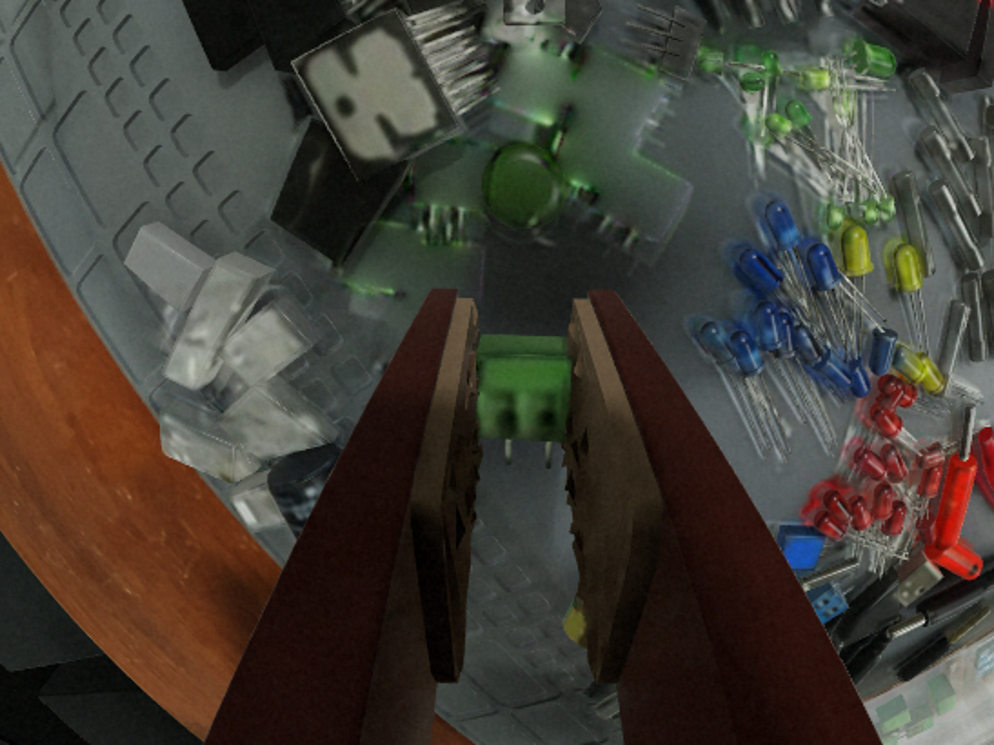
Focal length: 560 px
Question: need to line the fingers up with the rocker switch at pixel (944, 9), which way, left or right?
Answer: It's right for the rocker switch at pixel (944, 9).

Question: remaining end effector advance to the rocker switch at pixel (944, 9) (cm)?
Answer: 1.7 cm in the pointing direction.

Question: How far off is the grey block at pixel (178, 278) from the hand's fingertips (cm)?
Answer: My estimate: 7.5 cm.

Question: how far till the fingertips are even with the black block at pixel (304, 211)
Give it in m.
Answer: 0.031 m along the approach axis.

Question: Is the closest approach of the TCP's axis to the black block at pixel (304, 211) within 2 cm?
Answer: No

